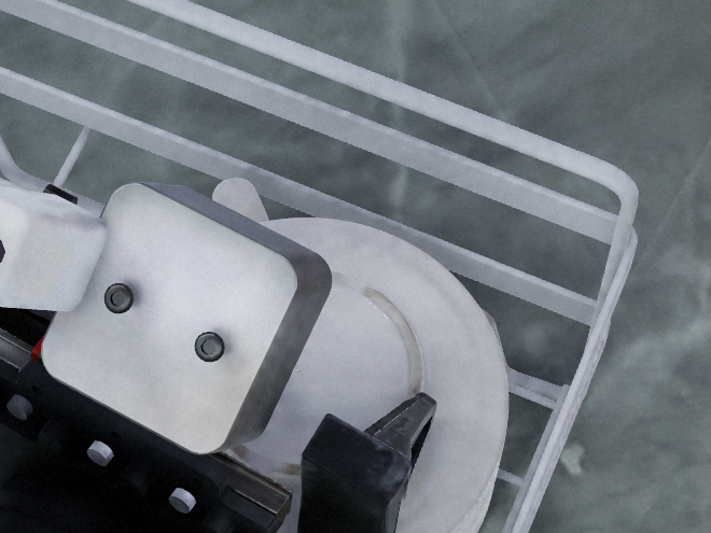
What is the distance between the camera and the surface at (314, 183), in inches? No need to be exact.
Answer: 29 inches
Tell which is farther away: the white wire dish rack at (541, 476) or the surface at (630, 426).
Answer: the surface at (630, 426)
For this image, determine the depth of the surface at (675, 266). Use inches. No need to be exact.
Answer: 29 inches
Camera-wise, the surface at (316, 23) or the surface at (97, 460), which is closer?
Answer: the surface at (97, 460)
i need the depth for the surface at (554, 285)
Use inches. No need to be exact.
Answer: 26 inches
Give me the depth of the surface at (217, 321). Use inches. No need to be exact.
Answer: 17 inches
